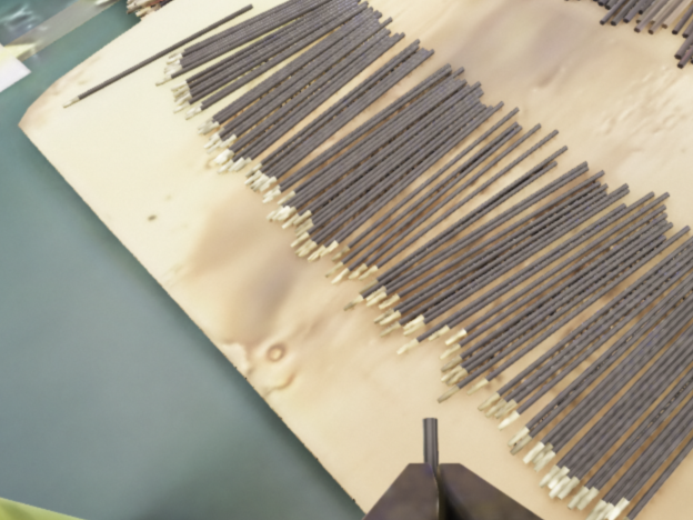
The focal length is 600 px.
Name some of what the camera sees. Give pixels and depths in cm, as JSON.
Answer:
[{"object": "thin dark stick", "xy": [558, 480], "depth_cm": 22.8}]

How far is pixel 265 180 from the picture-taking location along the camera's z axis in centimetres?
33.0

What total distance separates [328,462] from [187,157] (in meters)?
0.192

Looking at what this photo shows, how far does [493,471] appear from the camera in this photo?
0.236 metres

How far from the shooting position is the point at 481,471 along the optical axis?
23.7 cm

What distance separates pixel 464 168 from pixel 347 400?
136mm

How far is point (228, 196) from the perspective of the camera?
332 millimetres

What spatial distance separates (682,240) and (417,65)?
17.5cm

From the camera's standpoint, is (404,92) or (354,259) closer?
(354,259)

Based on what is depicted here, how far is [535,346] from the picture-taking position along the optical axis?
0.850 ft

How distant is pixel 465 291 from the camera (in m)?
0.278

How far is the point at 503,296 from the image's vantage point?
276 mm

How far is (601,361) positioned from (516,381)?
0.122 ft

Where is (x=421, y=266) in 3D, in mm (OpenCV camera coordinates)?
(37, 4, 288)

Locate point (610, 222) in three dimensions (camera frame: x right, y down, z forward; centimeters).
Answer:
(12.7, -1.7, 28.4)

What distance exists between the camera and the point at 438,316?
10.81 inches
